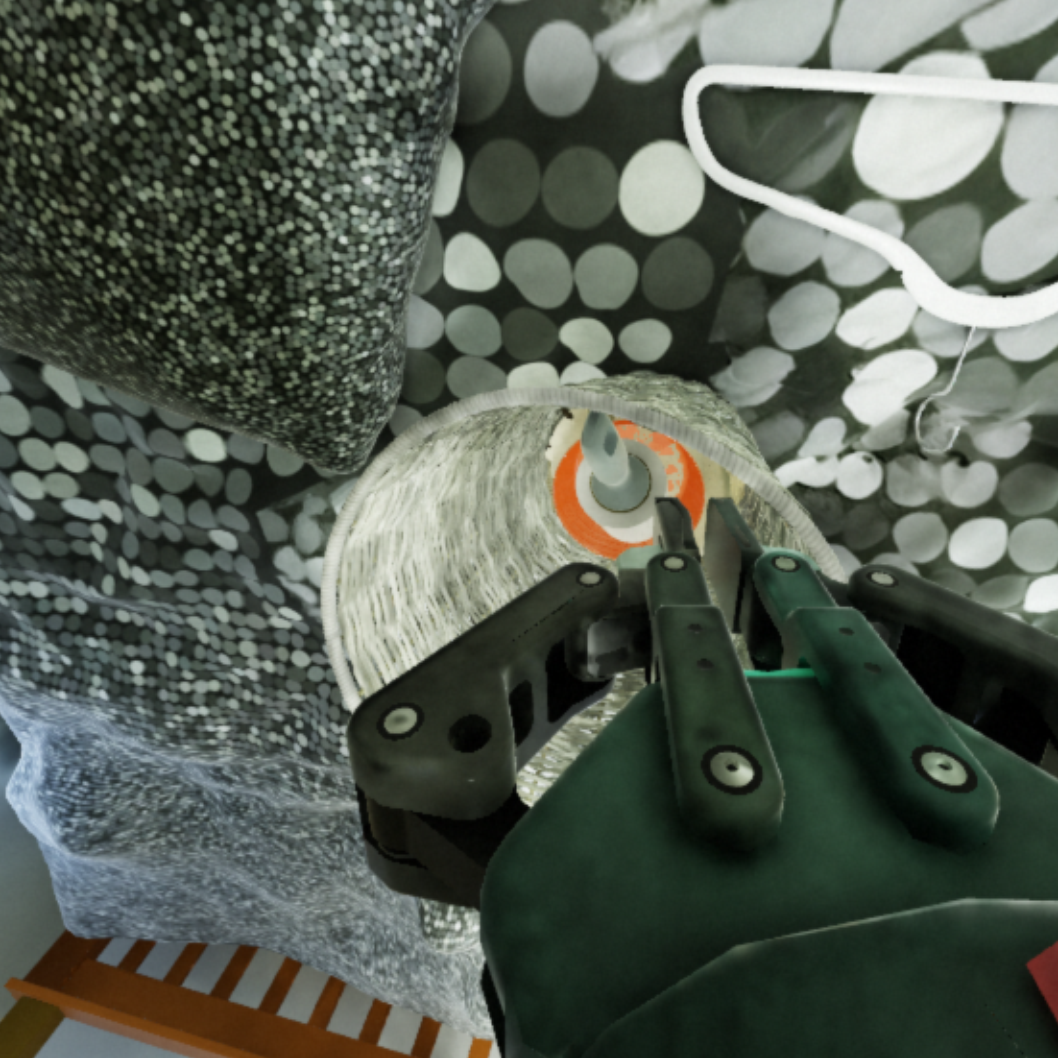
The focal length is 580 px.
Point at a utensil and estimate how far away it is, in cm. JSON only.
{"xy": [615, 471], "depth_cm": 30.7}
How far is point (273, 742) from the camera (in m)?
0.784
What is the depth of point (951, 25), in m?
0.338
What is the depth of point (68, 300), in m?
0.397
